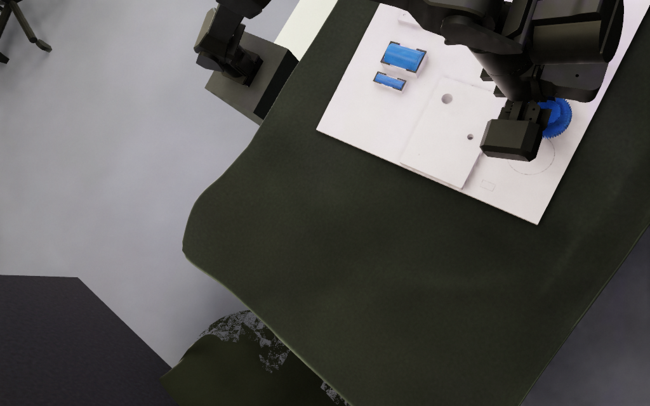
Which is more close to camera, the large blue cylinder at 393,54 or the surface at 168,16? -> The large blue cylinder at 393,54.
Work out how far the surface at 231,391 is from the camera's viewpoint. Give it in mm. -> 1489 mm.
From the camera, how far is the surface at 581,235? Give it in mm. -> 571 mm.
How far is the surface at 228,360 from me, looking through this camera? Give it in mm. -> 1528 mm.
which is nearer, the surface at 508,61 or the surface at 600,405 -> The surface at 508,61.
